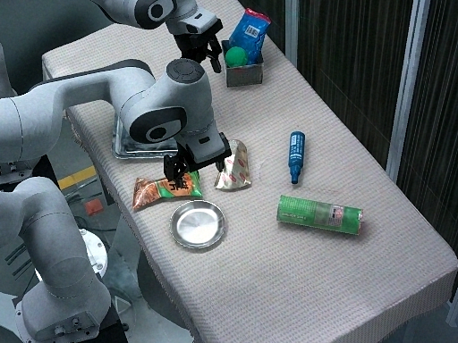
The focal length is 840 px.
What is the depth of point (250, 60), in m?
2.318
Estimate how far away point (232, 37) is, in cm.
234.7
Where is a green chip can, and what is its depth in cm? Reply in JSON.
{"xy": [317, 218], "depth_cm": 204.2}
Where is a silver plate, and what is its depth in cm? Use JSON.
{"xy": [204, 230], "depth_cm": 209.7}
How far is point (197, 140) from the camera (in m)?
1.629
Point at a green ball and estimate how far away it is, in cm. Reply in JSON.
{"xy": [231, 60], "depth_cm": 229.1}
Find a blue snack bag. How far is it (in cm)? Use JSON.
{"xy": [252, 41], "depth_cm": 232.2}
